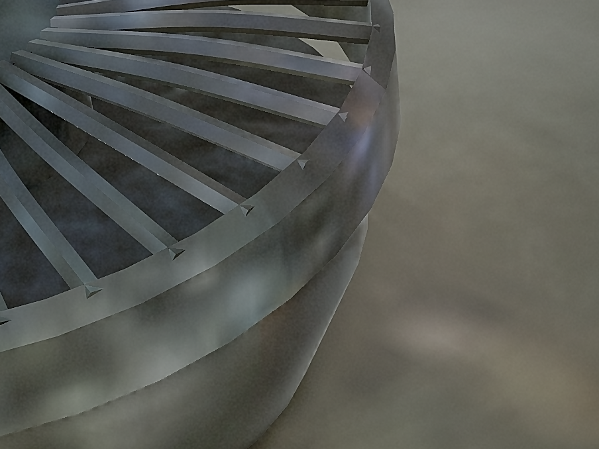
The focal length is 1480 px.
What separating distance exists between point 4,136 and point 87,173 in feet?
0.157

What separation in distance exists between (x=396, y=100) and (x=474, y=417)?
0.258 feet

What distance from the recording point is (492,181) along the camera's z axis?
443 mm

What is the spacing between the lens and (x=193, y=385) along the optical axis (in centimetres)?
29.8

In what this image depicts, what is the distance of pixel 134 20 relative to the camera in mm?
327

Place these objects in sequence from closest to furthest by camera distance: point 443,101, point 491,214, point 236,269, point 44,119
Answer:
point 236,269
point 44,119
point 491,214
point 443,101

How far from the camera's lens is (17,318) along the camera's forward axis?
26.7cm

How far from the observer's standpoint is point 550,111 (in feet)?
1.575

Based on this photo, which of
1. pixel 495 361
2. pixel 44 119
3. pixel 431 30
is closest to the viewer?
pixel 44 119

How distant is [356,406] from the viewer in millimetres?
356

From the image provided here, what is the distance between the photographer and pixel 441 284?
398 millimetres

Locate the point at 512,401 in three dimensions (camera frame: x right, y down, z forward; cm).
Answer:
(5.1, 4.3, 35.7)

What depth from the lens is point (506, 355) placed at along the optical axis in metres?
0.372

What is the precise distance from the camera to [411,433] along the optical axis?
0.347 meters

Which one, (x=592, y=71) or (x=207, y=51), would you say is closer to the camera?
(x=207, y=51)

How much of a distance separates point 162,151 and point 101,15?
5.2 centimetres

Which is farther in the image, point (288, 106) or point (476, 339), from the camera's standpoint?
point (476, 339)

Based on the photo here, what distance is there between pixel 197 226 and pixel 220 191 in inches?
1.49

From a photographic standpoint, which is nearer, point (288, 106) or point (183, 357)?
point (183, 357)

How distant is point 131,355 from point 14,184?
40 millimetres

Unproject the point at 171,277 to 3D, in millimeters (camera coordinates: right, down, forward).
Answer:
(-24, 10, 275)

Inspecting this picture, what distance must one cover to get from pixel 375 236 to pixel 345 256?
87 millimetres

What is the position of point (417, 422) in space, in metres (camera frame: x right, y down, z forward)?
(0.028, 0.047, 0.351)
